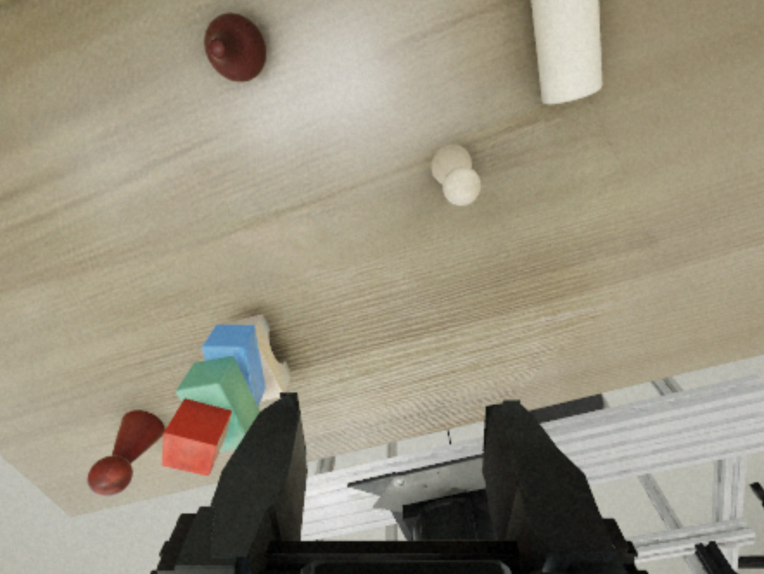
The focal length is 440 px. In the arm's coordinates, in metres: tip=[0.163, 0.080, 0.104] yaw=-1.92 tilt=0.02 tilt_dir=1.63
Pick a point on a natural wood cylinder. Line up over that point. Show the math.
Natural wood cylinder: at (555, 14)
Where the gripper would land: (394, 213)
Offset right in the image: about 0.077 m
Offset up in the image: about 0.110 m
Image right, in the arm's axes = (cos(yaw), sin(yaw)) = (cos(-1.92), sin(-1.92)) = (-0.342, -0.940)
Image up, in the arm's axes = (-sin(yaw), cos(yaw)) = (0.940, -0.342)
Move = offset right * image right + offset up * image up = 0.077 * (-0.342, -0.940) + 0.110 * (0.940, -0.342) = (0.077, -0.110) m
New position = tip + move = (0.163, 0.080) + (0.077, -0.110) = (0.240, -0.030) m
Length of the move = sqrt(0.077^2 + (-0.110)^2) = 0.134 m
Lined up before the move (within 0.02 m)? 0.134 >= 0.02, so no
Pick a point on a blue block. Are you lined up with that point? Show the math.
Blue block: at (248, 346)
Where the gripper would land: (394, 213)
Offset right in the image: about -0.098 m
Offset up in the image: about -0.077 m
Image right, in the arm's axes = (cos(yaw), sin(yaw)) = (cos(-1.92), sin(-1.92)) = (-0.342, -0.940)
Image up, in the arm's axes = (-sin(yaw), cos(yaw)) = (0.940, -0.342)
Move = offset right * image right + offset up * image up = -0.098 * (-0.342, -0.940) + (-0.077) * (0.940, -0.342) = (-0.039, 0.118) m
New position = tip + move = (0.163, 0.080) + (-0.039, 0.118) = (0.124, 0.198) m
Length of the move = sqrt((-0.039)^2 + 0.118^2) = 0.124 m
Lined up (within 0.02 m)? 0.124 >= 0.02, so no
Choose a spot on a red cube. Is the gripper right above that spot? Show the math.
Red cube: at (192, 450)
Where the gripper would land: (394, 213)
Offset right in the image: about -0.114 m
Offset up in the image: about -0.102 m
Image right, in the arm's axes = (cos(yaw), sin(yaw)) = (cos(-1.92), sin(-1.92)) = (-0.342, -0.940)
Image up, in the arm's axes = (-sin(yaw), cos(yaw)) = (0.940, -0.342)
Move = offset right * image right + offset up * image up = -0.114 * (-0.342, -0.940) + (-0.102) * (0.940, -0.342) = (-0.057, 0.142) m
New position = tip + move = (0.163, 0.080) + (-0.057, 0.142) = (0.106, 0.222) m
Length of the move = sqrt((-0.057)^2 + 0.142^2) = 0.153 m
Lined up (within 0.02 m)? 0.153 >= 0.02, so no
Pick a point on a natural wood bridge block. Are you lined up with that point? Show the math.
Natural wood bridge block: at (273, 372)
Where the gripper would land: (394, 213)
Offset right in the image: about -0.090 m
Offset up in the image: about -0.117 m
Image right, in the arm's axes = (cos(yaw), sin(yaw)) = (cos(-1.92), sin(-1.92)) = (-0.342, -0.940)
Image up, in the arm's axes = (-sin(yaw), cos(yaw)) = (0.940, -0.342)
Move = offset right * image right + offset up * image up = -0.090 * (-0.342, -0.940) + (-0.117) * (0.940, -0.342) = (-0.079, 0.125) m
New position = tip + move = (0.163, 0.080) + (-0.079, 0.125) = (0.084, 0.205) m
Length of the move = sqrt((-0.079)^2 + 0.125^2) = 0.148 m
Lined up (within 0.02 m)? 0.148 >= 0.02, so no
